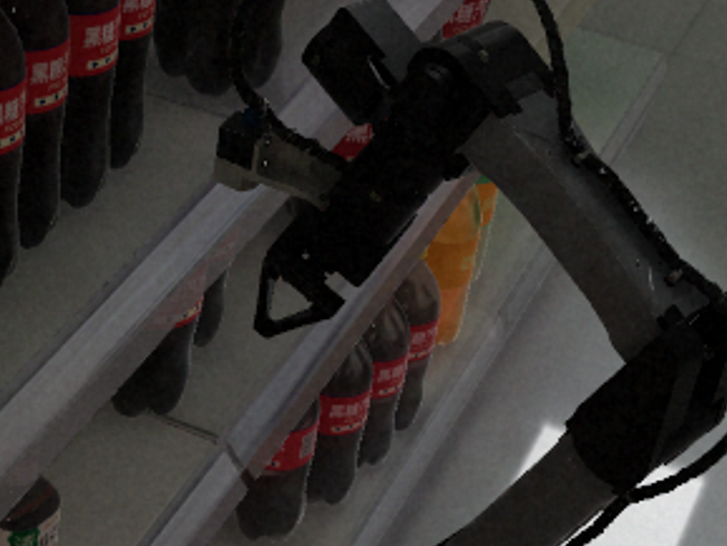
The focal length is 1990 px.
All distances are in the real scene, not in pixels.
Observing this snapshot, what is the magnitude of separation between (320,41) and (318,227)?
0.127m

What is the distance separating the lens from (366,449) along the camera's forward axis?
2353mm

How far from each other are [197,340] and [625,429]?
69.4cm

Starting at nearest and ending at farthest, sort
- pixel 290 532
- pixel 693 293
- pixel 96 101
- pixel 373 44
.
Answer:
pixel 693 293 → pixel 373 44 → pixel 96 101 → pixel 290 532

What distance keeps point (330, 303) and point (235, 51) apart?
0.601ft

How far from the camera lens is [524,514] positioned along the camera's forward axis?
1.380 metres

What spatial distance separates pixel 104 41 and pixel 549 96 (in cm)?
32.1

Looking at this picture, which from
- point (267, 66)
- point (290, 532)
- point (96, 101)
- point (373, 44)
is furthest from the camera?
point (290, 532)

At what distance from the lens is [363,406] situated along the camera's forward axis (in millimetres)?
2242

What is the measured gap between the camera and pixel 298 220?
1367 mm

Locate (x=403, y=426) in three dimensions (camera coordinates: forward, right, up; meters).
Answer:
(2.439, 0.049, -0.188)

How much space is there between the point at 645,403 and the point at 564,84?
0.207 meters

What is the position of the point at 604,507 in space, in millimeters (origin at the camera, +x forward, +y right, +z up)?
(1349, 165, -160)

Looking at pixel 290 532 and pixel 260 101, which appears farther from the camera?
pixel 290 532

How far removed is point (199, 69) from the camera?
1604 mm

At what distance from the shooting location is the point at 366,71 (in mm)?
1344

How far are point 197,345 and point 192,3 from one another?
414mm

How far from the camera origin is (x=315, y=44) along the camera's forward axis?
1.357 metres

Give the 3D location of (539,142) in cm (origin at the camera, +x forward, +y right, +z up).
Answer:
(126.3, 11.2, 8.3)

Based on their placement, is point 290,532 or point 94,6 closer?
point 94,6

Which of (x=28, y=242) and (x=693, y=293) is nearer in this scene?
(x=693, y=293)

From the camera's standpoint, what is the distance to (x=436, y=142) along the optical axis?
1.327m

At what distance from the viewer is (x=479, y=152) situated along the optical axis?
4.209ft
